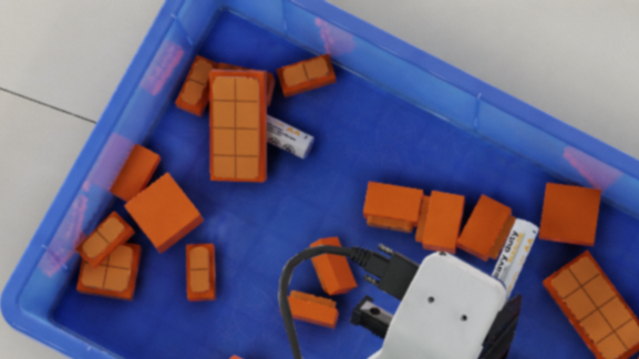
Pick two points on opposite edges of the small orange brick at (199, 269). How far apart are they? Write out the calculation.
Physical span ≈ 3.3 cm
Opposite edges: (199, 243), (201, 300)
Span in pixels = √((201 - 199)² + (300 - 243)²) = 57 px
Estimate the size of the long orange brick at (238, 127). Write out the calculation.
Physical span ≈ 6.5 cm
Opposite edges: (238, 70), (238, 181)
Span in pixels = 181 - 70 = 111 px
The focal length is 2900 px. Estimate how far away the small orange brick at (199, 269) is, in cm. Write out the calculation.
Distance from the camera = focal length · physical span / span in pixels = 2900 · 3.3 / 57 = 167.9 cm
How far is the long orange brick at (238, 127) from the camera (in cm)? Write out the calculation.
Distance from the camera = focal length · physical span / span in pixels = 2900 · 6.5 / 111 = 169.8 cm
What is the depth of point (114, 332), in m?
1.689
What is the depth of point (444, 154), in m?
1.699
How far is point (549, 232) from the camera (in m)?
1.674
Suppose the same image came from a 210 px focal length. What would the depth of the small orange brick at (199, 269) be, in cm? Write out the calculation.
Distance from the camera = focal length · physical span / span in pixels = 210 · 3.3 / 57 = 12.2 cm
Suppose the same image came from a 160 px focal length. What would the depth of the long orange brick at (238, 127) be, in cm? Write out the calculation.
Distance from the camera = focal length · physical span / span in pixels = 160 · 6.5 / 111 = 9.4 cm
